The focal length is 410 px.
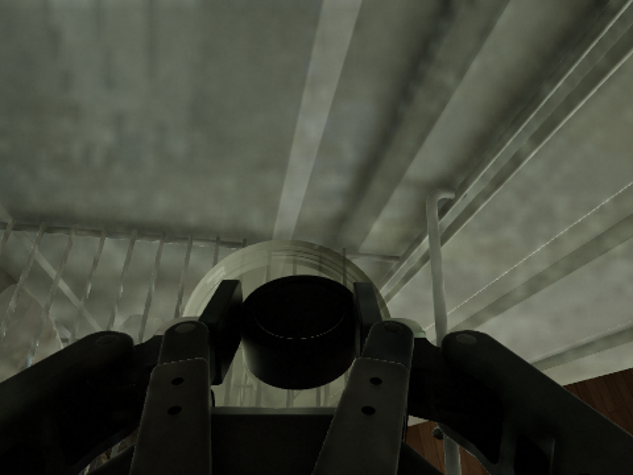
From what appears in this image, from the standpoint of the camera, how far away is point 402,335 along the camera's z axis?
0.348 feet

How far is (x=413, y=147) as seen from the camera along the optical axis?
15.8 centimetres

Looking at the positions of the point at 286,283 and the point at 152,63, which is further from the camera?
the point at 286,283

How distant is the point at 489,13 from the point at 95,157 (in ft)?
0.487

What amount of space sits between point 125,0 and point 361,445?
0.121m

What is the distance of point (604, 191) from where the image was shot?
181 mm

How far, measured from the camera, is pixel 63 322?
35.4 centimetres

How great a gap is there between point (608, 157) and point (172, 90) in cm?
16.8

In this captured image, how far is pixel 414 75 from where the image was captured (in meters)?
0.137

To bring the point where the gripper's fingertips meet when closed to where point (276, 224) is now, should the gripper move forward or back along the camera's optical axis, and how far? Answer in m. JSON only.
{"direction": "forward", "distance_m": 0.051}

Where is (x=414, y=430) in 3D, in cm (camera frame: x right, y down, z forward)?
(38.9, 76.2, 159.8)

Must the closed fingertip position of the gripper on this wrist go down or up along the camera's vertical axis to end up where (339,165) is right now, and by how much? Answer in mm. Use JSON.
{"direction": "up", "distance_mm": 56}

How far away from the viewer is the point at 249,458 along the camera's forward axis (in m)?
0.071

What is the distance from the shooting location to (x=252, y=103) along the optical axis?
0.461ft

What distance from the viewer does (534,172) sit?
0.553ft

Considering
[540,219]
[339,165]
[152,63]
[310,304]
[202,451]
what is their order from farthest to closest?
1. [540,219]
2. [339,165]
3. [310,304]
4. [152,63]
5. [202,451]

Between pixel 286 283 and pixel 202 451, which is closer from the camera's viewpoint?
pixel 202 451

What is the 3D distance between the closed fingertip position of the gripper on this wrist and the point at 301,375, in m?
0.030

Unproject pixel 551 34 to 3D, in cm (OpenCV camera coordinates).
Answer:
(6.8, -5.8, 11.5)

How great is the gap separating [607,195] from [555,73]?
0.303 ft

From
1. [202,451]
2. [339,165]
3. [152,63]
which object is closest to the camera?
[202,451]

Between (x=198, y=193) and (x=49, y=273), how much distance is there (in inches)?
5.93

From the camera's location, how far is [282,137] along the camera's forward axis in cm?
15.5

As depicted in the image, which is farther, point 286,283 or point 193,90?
point 286,283

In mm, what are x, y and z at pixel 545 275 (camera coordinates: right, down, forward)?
(156, 26, 274)

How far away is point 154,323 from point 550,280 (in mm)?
258

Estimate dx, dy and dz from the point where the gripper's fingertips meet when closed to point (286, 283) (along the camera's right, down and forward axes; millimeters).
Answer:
(-6, -7, 6)
